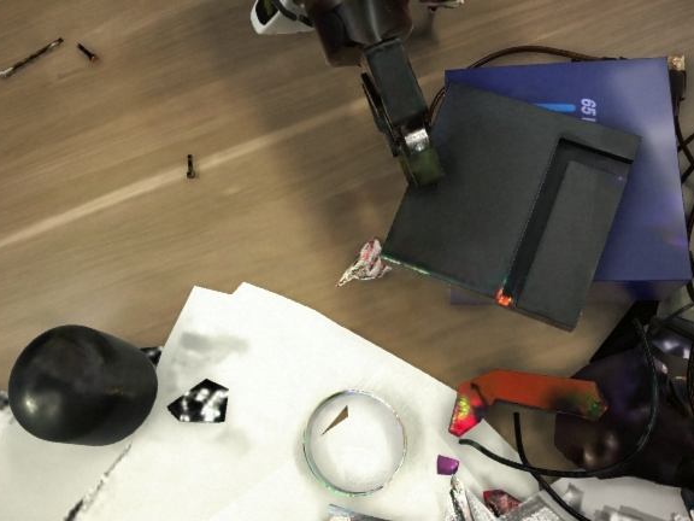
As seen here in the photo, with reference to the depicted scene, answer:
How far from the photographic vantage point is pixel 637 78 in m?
0.552

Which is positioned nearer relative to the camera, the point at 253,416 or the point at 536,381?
the point at 536,381

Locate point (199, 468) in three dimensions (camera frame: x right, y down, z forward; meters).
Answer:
(-0.126, 0.177, 0.601)

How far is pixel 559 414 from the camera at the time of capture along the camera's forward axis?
0.555 m

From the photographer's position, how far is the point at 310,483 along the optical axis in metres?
0.585

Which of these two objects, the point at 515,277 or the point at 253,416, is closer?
the point at 515,277

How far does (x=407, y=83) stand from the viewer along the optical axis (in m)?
0.486

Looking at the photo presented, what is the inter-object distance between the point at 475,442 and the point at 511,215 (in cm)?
17.9

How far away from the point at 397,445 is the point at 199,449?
0.169 metres

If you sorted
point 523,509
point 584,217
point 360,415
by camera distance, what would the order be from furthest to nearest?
1. point 360,415
2. point 523,509
3. point 584,217

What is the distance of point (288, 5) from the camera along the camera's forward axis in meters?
0.562

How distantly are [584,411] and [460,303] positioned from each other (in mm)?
130

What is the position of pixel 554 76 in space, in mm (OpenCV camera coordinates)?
(164, -145, 561)

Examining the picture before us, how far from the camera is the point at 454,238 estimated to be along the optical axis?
519mm

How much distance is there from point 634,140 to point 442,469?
291 mm

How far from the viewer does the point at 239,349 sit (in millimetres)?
624

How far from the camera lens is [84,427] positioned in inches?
20.87

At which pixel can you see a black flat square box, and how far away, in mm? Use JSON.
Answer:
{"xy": [494, 236], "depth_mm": 515}
